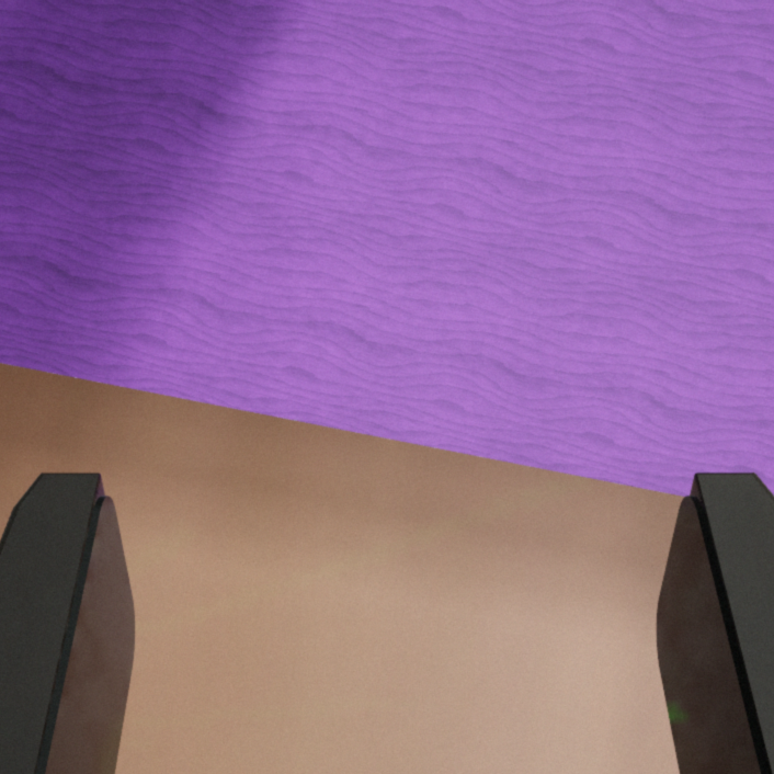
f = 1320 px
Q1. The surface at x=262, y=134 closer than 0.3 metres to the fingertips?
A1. No.

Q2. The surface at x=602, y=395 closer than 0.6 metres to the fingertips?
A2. Yes.

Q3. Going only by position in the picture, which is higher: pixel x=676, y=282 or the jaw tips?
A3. Pixel x=676, y=282.

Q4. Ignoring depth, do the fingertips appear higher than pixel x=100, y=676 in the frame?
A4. Yes.

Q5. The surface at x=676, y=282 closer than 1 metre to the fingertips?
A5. Yes.

